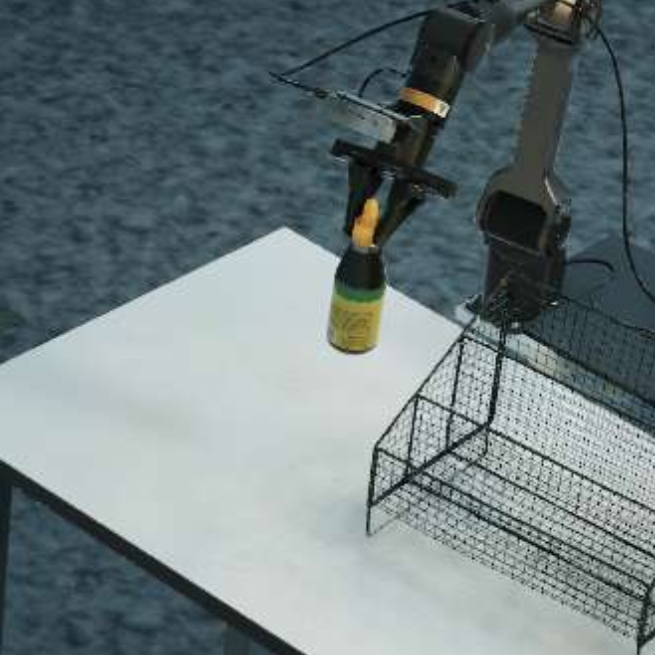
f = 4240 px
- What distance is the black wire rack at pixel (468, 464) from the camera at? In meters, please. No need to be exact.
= 4.5
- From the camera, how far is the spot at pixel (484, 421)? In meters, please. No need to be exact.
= 4.7
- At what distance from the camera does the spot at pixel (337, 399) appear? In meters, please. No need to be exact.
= 4.8
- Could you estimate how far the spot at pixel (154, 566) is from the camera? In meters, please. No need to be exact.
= 4.5
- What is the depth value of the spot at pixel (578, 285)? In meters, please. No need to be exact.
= 5.0
